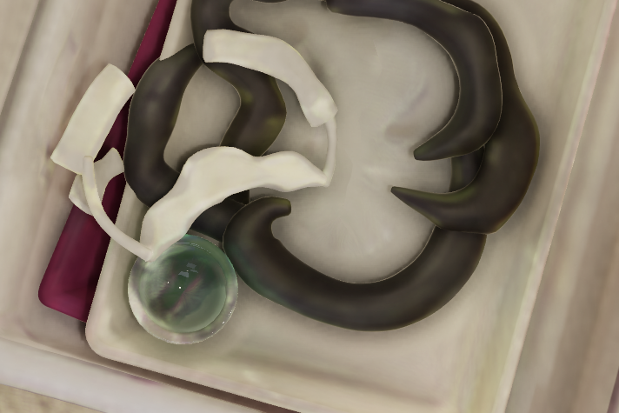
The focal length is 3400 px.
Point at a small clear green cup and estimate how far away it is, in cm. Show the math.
Location: (166, 308)
Edge pixels: (134, 315), (233, 268)
Apparent span = sqrt((233 - 134)^2 + (315 - 268)^2) = 110 px
True span ≈ 3.5 cm
Distance = focal length * true span / apparent span = 3400 * 3.5 / 110 = 108.2 cm
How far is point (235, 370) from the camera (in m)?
1.082
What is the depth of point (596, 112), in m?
1.127
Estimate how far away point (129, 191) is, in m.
1.087
